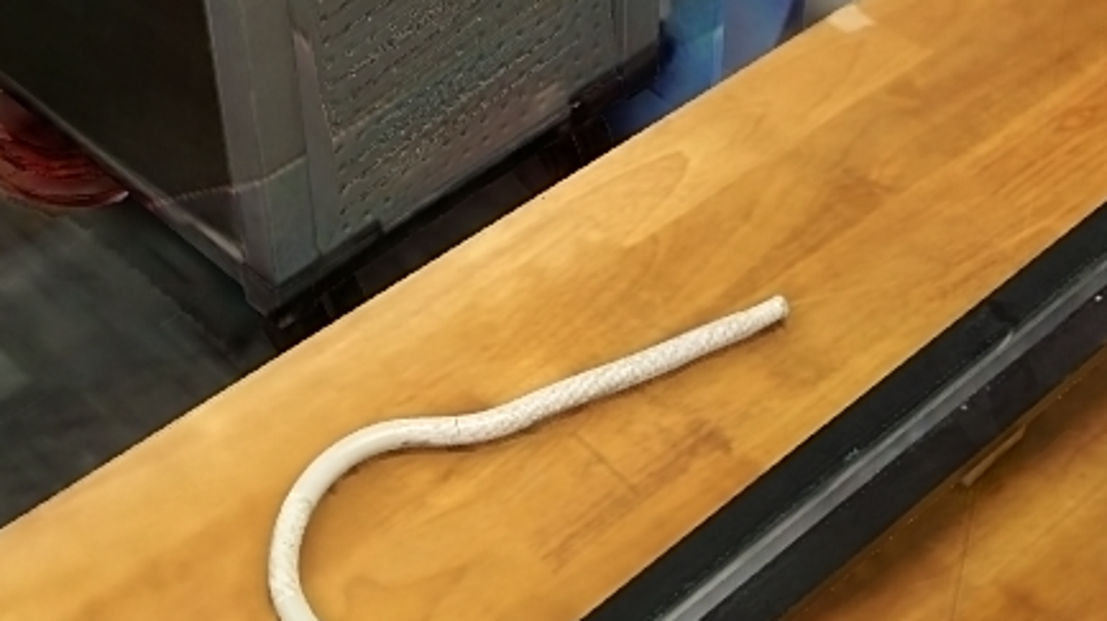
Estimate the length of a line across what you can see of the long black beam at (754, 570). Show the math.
Physical size: about 6.9 cm
Edge pixels: (710, 515), (793, 620)
Apparent size = sqrt((793 - 710)^2 + (620 - 515)^2) = 134 px
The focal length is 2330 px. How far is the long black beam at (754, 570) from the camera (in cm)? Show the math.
Depth = focal length * physical size / apparent size = 2330 * 6.9 / 134 = 120.0 cm
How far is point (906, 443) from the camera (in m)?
1.216
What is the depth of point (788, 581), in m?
1.147
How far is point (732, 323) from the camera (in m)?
1.327
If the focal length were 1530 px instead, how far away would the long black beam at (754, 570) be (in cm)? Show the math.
Depth = focal length * physical size / apparent size = 1530 * 6.9 / 134 = 78.8 cm
